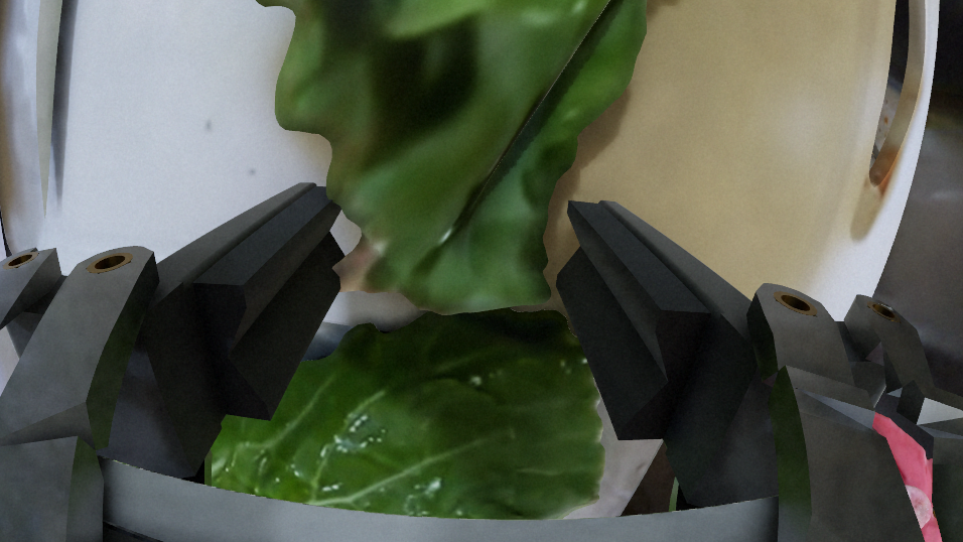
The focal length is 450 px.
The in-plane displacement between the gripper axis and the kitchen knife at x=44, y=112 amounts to 161 mm to the left and 50 mm up.
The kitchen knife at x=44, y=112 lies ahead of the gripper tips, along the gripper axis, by 28 mm.
